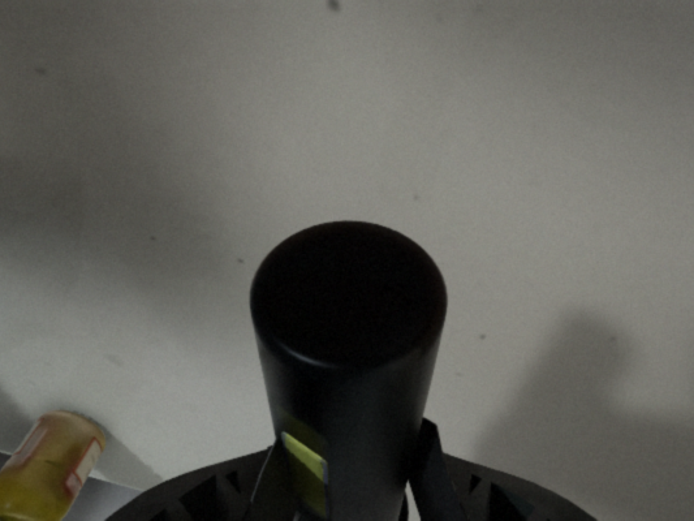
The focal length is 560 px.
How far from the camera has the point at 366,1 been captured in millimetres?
160

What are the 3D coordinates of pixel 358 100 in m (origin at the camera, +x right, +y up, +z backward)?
(0.004, 0.051, -0.179)

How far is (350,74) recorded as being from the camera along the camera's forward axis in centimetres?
17.4

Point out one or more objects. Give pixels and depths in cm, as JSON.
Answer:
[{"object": "black flashlight", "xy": [339, 354], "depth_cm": 6.5}, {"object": "small yellow bottle", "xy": [55, 483], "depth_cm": 29.4}]

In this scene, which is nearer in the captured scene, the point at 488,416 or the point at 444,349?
the point at 444,349

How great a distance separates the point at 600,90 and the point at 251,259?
5.52 inches

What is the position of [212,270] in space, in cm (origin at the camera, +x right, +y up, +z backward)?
(-5.7, -0.4, -23.6)

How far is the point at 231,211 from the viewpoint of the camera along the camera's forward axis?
0.706ft

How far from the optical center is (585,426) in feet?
0.841

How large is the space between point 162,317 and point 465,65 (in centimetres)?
17.5

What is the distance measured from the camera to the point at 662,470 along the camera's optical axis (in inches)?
10.48

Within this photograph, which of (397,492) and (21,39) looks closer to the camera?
(397,492)

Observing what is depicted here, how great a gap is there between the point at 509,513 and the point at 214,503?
47 mm

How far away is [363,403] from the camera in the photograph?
0.227 feet

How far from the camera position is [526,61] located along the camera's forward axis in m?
0.163

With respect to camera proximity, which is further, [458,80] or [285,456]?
[458,80]

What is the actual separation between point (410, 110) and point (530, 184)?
0.048 metres

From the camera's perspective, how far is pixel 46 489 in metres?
0.290
